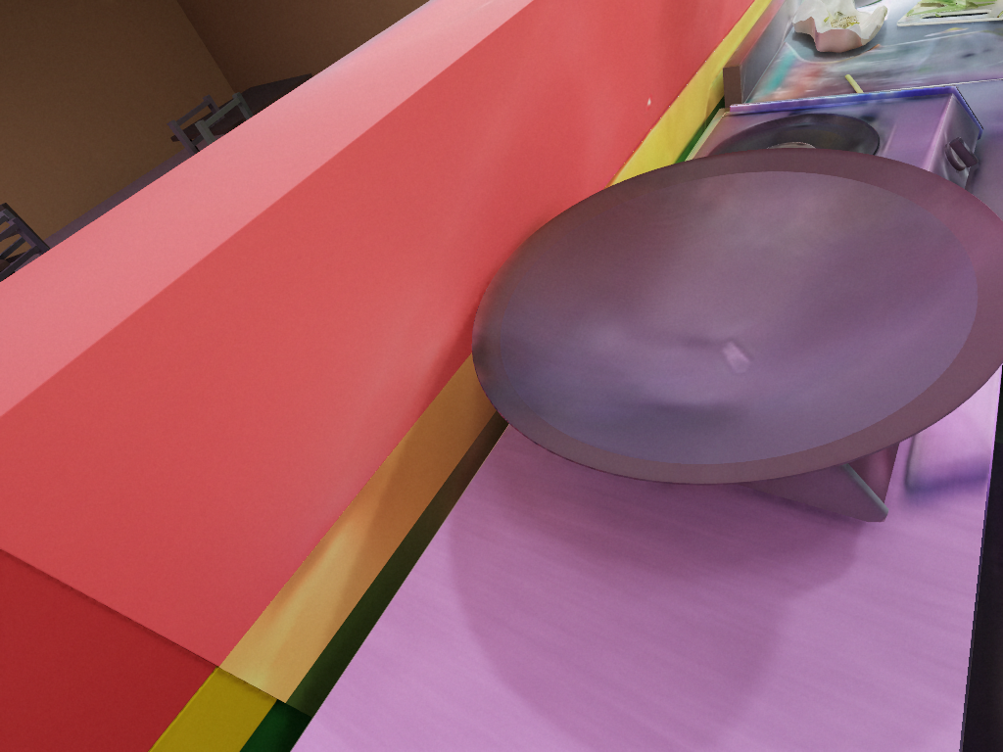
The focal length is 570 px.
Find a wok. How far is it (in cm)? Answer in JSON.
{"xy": [620, 354], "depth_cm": 64.6}
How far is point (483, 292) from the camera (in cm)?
73.1
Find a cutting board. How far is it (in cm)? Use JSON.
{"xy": [997, 8], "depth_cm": 112.7}
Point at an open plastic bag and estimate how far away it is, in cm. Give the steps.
Position in the image: (806, 23)
Edge pixels: (793, 26), (881, 26)
Apparent span = 881 − 793 = 88 px
Real span ≈ 20.8 cm
Depth = focal length × real span ÷ apparent span = 570 × 20.8 ÷ 88 = 134.7 cm
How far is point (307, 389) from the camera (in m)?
0.546
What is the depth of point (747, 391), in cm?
54.7
